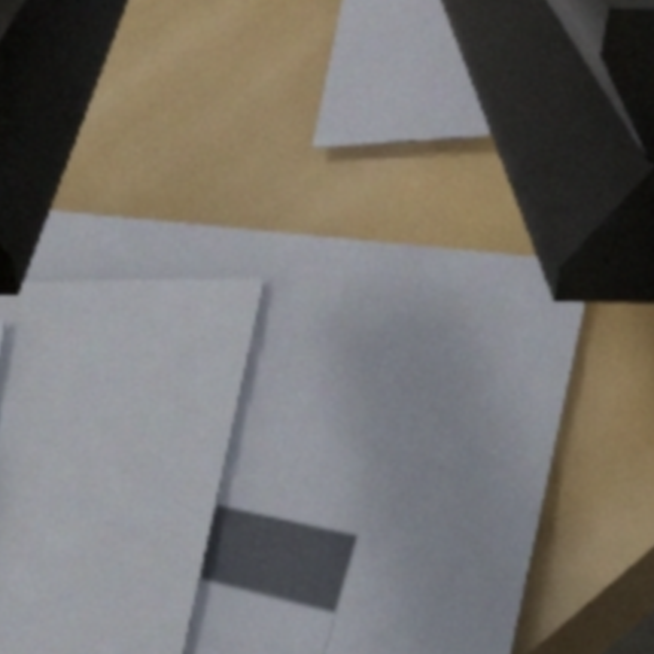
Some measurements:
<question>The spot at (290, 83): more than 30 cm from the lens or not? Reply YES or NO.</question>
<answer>NO</answer>
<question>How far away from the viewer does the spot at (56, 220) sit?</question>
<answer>19.1 cm</answer>
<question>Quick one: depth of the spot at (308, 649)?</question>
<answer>14.0 cm</answer>
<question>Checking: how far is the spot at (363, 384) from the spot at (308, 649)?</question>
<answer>3.8 cm</answer>
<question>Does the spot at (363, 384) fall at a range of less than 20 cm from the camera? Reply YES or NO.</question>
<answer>YES</answer>
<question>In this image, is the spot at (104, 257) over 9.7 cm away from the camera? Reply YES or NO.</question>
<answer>YES</answer>
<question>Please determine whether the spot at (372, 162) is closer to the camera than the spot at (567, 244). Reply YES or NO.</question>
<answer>NO</answer>
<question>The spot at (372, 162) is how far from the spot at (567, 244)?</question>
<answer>11.2 cm</answer>
